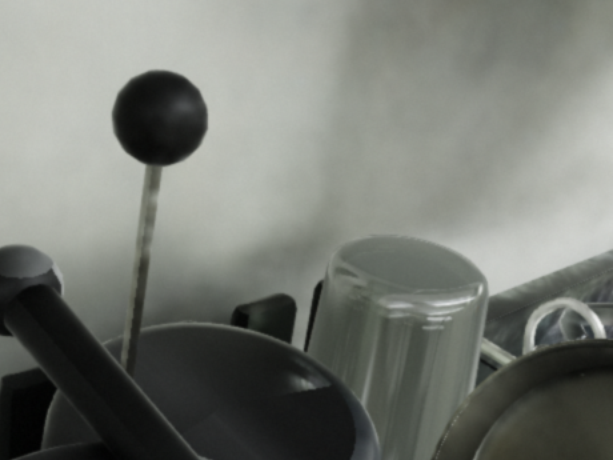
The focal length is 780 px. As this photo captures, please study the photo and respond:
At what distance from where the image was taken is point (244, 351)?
221 mm

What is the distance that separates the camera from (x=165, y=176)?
0.273 meters

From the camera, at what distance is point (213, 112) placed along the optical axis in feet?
0.904

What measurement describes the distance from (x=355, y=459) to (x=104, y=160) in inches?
4.94

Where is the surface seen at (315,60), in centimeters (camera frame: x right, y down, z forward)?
(0.3, -6.6, 30.0)

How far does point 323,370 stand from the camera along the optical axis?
0.222 metres

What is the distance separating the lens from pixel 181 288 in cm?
30.5

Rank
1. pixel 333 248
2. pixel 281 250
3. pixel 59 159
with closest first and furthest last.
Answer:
pixel 59 159
pixel 281 250
pixel 333 248

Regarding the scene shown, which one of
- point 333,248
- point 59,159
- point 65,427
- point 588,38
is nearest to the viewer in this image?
point 65,427

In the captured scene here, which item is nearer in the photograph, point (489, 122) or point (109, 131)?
point (109, 131)

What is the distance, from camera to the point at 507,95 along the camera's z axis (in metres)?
0.415

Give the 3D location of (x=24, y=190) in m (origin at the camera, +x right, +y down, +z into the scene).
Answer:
(-0.086, -0.012, 0.236)

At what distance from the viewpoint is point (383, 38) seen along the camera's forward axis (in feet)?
1.058

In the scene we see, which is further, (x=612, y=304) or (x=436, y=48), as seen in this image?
(x=612, y=304)

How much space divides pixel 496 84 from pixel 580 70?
90 mm

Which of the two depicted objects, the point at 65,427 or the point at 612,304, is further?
the point at 612,304

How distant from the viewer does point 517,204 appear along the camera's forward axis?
1.584ft

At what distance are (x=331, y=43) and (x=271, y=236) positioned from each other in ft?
0.275

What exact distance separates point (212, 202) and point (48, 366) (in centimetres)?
18.0

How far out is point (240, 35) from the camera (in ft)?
0.880

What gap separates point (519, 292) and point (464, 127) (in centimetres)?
17.3

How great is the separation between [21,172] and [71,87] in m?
0.030

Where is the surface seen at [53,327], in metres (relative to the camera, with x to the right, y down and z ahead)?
(-0.039, 0.015, 0.121)
